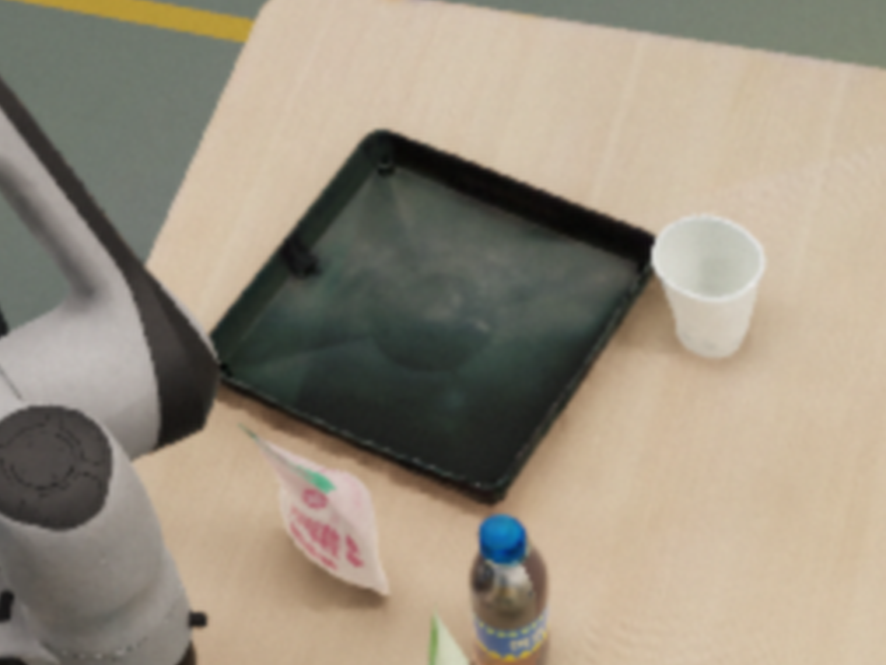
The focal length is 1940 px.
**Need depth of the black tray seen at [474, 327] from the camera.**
1.55 meters

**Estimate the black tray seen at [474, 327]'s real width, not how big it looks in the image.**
0.28 meters

